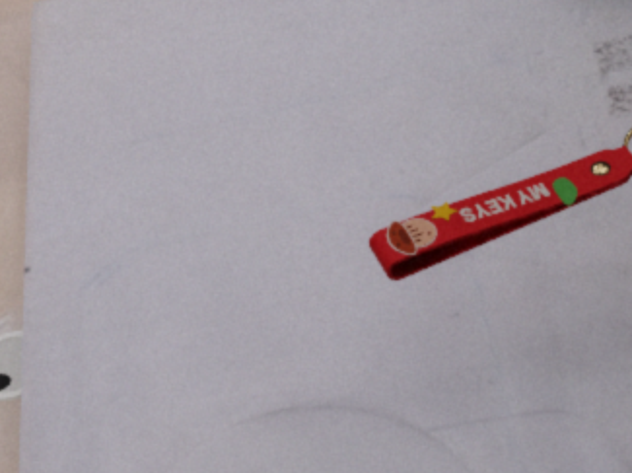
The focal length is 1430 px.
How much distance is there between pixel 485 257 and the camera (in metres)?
0.628

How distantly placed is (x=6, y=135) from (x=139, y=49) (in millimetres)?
84

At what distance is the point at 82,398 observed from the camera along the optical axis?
0.613 meters

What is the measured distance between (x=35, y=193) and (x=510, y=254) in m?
0.235

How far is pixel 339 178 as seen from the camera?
0.673 metres

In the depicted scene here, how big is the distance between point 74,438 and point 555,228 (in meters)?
0.227

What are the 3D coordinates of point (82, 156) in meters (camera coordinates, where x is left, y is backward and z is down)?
(0.116, -0.711, -0.040)

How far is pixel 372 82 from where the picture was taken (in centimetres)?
71.2

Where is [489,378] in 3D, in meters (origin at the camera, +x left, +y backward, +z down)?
(-0.071, -0.586, 0.058)

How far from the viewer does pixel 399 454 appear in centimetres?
57.0

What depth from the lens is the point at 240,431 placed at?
0.589m

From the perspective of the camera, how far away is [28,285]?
26.01 inches

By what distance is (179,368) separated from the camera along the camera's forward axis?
61.5cm
